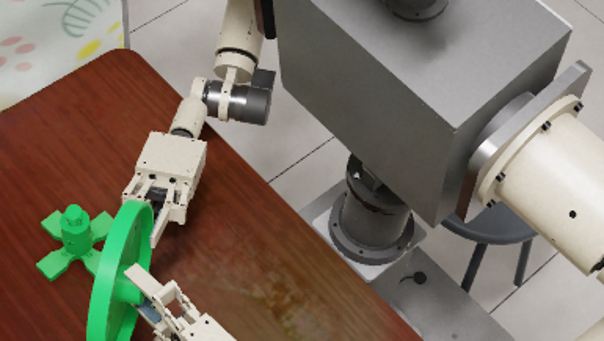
Query: what is distance of the green round plate at 115,261 to the camera
Use metres. Just the number.
Result: 1.1
Query: Would you say point 115,186 sits under 3 m away from the camera?
Result: yes
Query: Camera-to-point 204,245 range in metres? Just the number.
Result: 1.5
Query: Who's closer to the camera, point 195,175 or point 576,263?
Result: point 576,263
Query: What's the distance to point 130,238 from the camera position in metres? Just the number.
Result: 1.2
